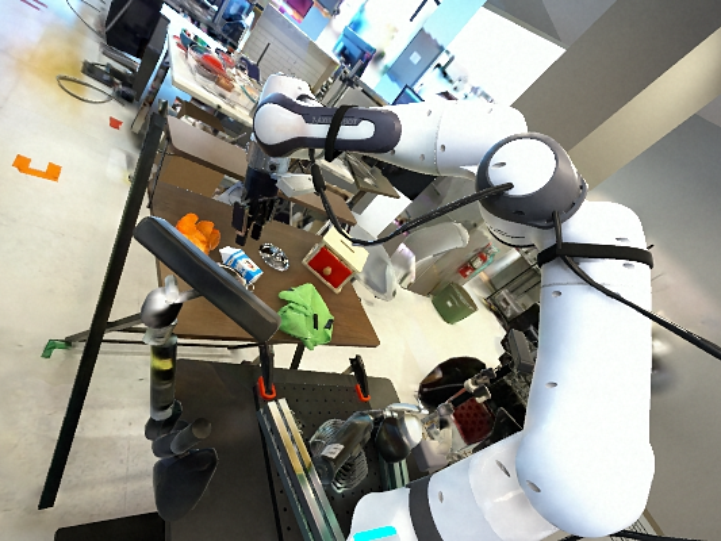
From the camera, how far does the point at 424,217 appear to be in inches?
16.21

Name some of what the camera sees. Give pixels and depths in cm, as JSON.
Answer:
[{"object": "green cloth", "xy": [309, 327], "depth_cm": 89.2}, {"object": "wooden box", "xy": [322, 260], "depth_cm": 105.8}]

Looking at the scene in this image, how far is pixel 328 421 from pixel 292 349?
1174mm

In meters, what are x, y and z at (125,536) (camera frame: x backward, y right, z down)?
(-0.923, -0.627, 0.704)

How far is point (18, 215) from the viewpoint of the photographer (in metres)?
1.28

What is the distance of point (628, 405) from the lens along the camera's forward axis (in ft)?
1.23

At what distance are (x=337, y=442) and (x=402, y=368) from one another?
1.88 meters

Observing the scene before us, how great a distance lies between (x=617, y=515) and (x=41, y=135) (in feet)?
7.45

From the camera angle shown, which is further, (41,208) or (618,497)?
(41,208)

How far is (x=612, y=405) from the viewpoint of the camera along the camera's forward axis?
0.37 m

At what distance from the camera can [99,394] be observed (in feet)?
3.64

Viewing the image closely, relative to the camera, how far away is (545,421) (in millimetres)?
377

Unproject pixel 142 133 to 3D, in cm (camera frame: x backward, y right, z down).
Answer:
(-212.3, -133.3, -83.7)

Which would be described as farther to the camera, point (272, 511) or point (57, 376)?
point (57, 376)

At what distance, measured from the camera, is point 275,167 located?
707mm

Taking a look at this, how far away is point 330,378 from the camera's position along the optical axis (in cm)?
83.2

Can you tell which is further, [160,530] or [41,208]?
[41,208]

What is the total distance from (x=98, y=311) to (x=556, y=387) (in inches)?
37.12
